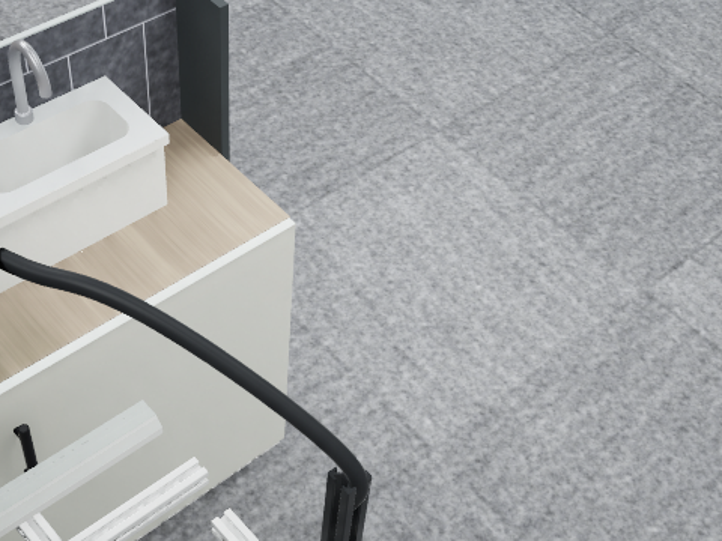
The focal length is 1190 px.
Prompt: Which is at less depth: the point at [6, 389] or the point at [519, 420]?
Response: point at [6, 389]

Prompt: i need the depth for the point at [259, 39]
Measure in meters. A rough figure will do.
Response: 2.4

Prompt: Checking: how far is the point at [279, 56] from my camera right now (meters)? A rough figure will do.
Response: 2.3

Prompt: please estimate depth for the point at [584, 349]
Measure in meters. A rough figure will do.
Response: 1.9

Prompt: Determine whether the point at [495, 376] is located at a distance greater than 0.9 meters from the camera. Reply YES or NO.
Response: YES

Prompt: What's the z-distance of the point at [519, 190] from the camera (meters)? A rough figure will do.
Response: 2.1

